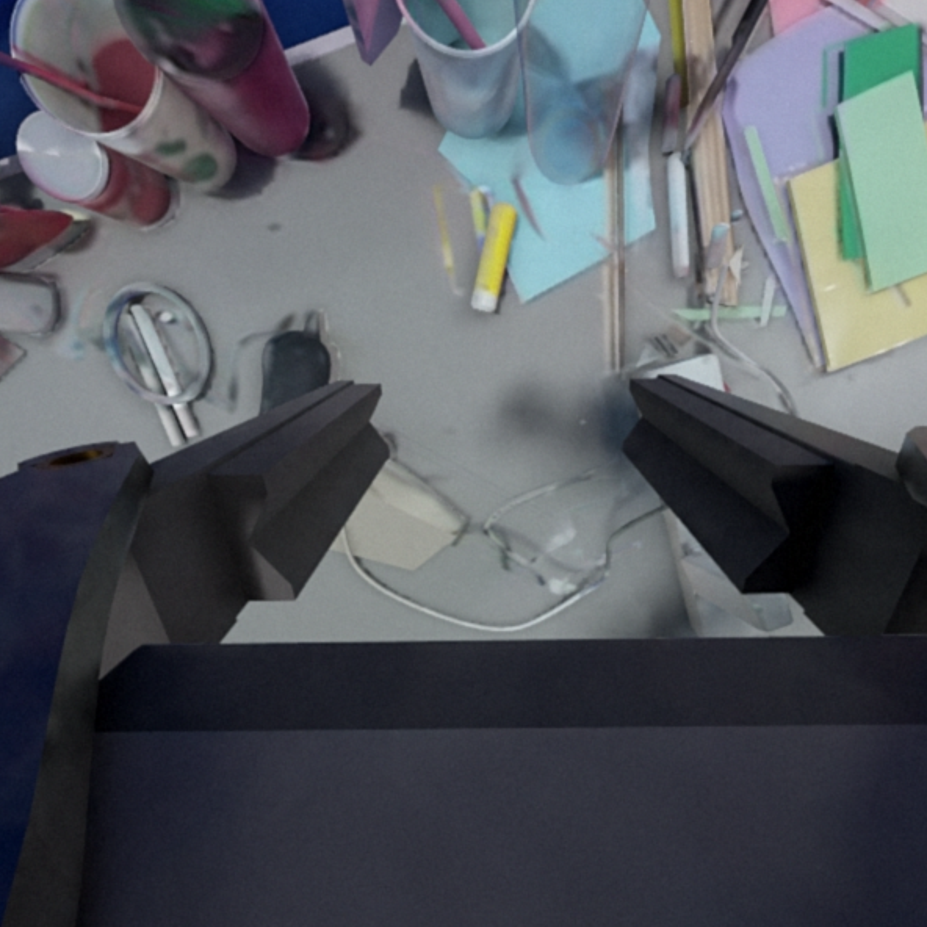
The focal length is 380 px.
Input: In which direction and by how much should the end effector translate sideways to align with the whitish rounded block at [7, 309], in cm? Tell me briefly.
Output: It's 35.3 cm left.
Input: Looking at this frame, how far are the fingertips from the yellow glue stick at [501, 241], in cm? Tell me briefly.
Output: That's about 20.3 cm.
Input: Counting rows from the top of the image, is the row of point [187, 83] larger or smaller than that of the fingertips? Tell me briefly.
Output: The row number is smaller for point [187, 83].
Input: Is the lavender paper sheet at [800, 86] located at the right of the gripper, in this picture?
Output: Yes.
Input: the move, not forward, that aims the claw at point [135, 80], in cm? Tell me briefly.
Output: Go 22.5 cm left and 15.7 cm up.
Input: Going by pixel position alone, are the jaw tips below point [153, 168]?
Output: Yes.
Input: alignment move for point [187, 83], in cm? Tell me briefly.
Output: The move is 16.1 cm left and 13.5 cm up.
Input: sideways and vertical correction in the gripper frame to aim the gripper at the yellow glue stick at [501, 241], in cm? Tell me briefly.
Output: Shift 0.3 cm right and 6.8 cm up.
